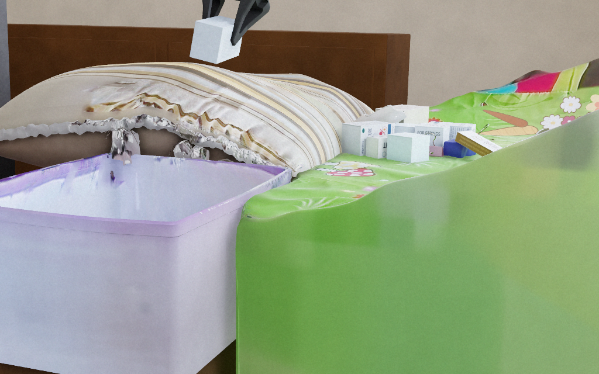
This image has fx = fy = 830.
Point (151, 155) appears at a camera distance of 40 inches.
Of point (252, 190) and point (47, 141), the more remote from the camera is point (47, 141).
The white carton at (357, 141) sits 44 inches from the camera.
Seen from the camera, point (159, 142) lies at a depth of 41 inches.
Point (200, 242) appears at a camera distance of 29 inches.
For point (302, 80) versus point (137, 120), the deeper object is point (302, 80).
